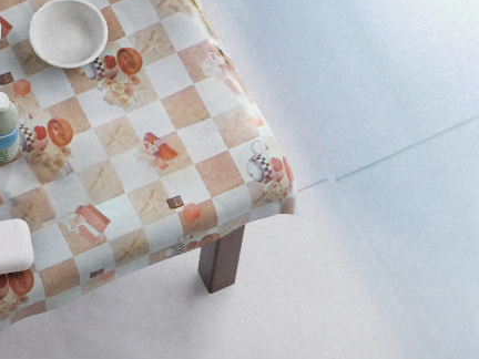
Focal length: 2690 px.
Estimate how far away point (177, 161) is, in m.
4.53
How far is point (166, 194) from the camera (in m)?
4.50
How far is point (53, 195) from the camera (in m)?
4.50
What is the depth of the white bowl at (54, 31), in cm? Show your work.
Real size ≈ 13.5 cm
Edge pixels: (28, 32), (107, 32)
Size in pixels = 107 - 28 = 79 px
Depth = focal length × real size / size in pixels = 2690 × 13.5 / 79 = 459.7 cm
